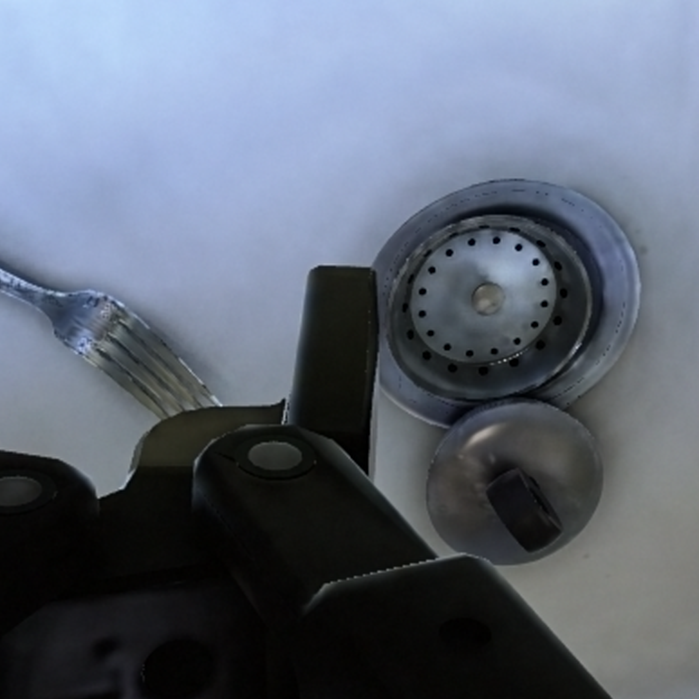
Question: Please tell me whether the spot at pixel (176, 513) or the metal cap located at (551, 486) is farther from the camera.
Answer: the metal cap located at (551, 486)

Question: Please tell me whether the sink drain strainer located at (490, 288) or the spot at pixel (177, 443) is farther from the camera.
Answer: the sink drain strainer located at (490, 288)

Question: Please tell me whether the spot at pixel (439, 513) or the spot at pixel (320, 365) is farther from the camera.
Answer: the spot at pixel (439, 513)

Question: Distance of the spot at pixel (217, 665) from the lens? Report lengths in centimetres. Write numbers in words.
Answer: twelve centimetres

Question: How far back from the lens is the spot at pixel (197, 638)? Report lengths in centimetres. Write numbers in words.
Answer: twelve centimetres

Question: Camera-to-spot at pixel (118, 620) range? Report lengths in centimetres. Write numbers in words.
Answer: eleven centimetres

